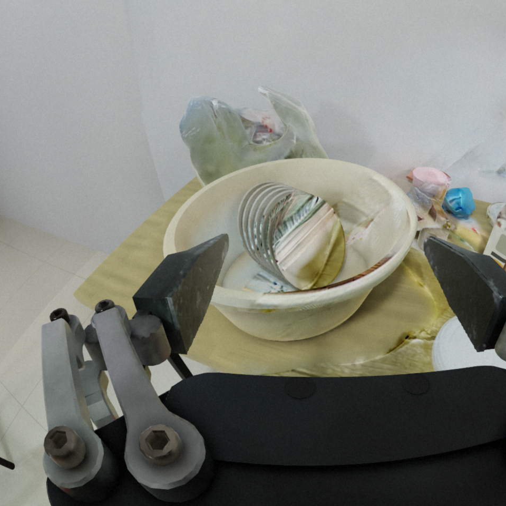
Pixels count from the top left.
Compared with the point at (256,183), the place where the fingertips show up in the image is lower.
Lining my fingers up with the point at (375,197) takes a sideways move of 0.106 metres right.
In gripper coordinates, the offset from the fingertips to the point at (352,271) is 0.071 metres right, 0.196 metres down and 0.319 metres forward.
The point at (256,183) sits 0.419 metres from the gripper's fingertips.
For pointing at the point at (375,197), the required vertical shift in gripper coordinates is down.
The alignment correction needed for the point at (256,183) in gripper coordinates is 0.099 metres left and 0.066 metres down.
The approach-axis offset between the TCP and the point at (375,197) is 0.361 metres.
